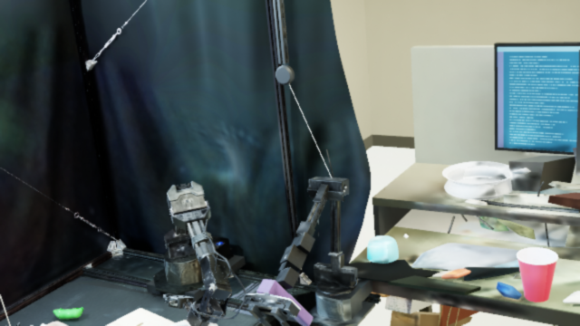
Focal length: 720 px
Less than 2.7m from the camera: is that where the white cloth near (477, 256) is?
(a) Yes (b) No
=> a
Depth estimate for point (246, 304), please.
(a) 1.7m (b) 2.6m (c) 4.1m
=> a
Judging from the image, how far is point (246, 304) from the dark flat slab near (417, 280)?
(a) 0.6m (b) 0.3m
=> a
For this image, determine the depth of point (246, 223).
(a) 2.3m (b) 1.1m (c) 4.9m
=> a
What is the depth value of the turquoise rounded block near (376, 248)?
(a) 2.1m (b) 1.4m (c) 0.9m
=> a
